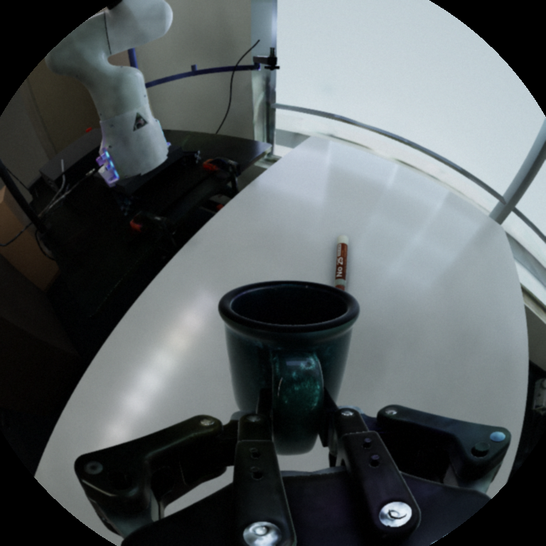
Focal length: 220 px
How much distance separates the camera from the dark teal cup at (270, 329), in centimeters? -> 11.3 cm.
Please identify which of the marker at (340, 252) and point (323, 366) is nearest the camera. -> Point (323, 366).
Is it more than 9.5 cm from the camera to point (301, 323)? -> Yes.
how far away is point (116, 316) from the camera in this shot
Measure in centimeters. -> 113.7 cm.
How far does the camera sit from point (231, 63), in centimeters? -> 61.0 cm.
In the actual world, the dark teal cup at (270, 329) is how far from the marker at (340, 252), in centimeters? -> 24.9 cm.
